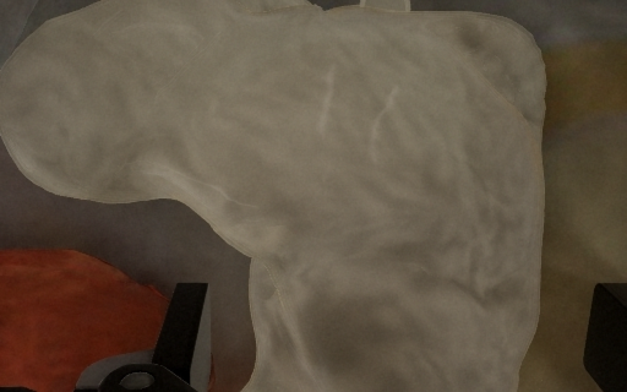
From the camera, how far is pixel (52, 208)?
The depth is 20.8 centimetres.
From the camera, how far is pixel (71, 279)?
The depth is 17.3 centimetres.
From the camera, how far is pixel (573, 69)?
The depth is 18.6 centimetres.
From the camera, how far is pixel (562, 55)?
The depth is 18.4 centimetres.
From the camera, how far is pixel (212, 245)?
The depth is 20.8 centimetres.
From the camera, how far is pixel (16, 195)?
The depth is 20.6 centimetres.
